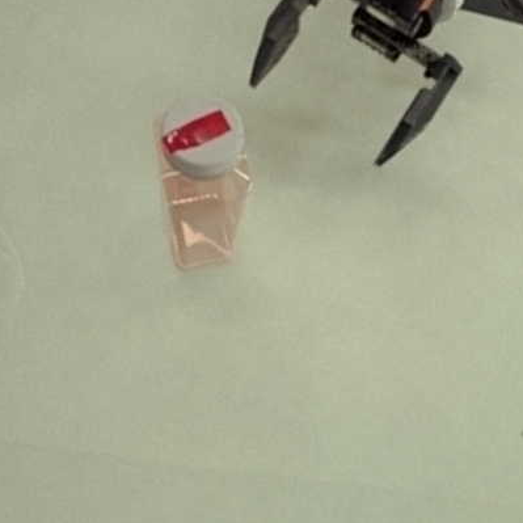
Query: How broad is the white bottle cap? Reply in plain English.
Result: The width across the white bottle cap works out to 3.8 cm.
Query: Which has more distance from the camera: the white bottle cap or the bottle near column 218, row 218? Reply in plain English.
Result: Comparing the white bottle cap and the bottle near column 218, row 218, the more distant object is the bottle.
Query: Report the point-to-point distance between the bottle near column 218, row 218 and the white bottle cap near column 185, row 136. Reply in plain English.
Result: Going straight from the bottle near column 218, row 218 to the white bottle cap near column 185, row 136 covers 6.1 cm.
